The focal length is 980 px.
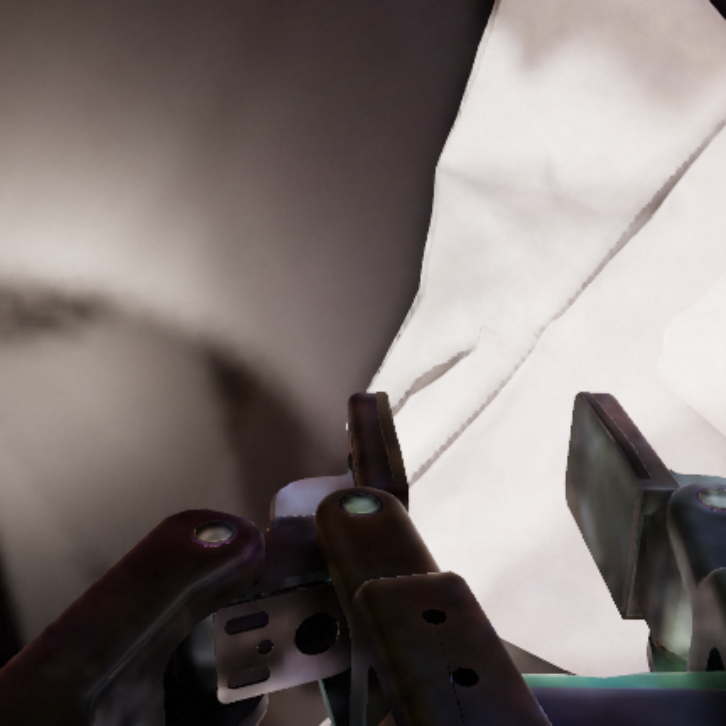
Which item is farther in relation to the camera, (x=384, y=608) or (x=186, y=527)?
(x=186, y=527)

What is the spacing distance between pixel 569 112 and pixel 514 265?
0.180 feet

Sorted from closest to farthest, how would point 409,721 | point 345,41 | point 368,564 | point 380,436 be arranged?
1. point 409,721
2. point 368,564
3. point 380,436
4. point 345,41

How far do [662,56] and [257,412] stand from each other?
190 mm

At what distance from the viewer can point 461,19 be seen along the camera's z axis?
340mm

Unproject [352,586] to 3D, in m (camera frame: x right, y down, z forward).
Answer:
(-0.001, 0.025, 0.108)

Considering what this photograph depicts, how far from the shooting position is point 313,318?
1.201 feet

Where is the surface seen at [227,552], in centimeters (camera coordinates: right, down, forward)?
(-1.6, 2.2, 11.3)

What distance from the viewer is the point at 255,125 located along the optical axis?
0.344 meters

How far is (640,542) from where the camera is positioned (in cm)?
13.8

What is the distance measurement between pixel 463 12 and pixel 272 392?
0.153 m

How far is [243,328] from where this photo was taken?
0.365m

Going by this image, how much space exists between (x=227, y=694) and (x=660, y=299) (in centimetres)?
27.4

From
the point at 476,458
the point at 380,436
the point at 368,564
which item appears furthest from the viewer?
the point at 476,458

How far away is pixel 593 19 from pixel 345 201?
10.3 centimetres

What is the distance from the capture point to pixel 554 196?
13.68 inches

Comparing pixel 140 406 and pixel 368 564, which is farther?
pixel 140 406

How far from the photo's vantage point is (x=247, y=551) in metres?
0.114

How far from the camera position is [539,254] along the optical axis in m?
0.341

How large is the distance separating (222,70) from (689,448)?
8.84 inches

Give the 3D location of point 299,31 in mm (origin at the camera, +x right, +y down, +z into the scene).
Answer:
(-22, -114, 336)

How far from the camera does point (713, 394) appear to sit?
36.9cm
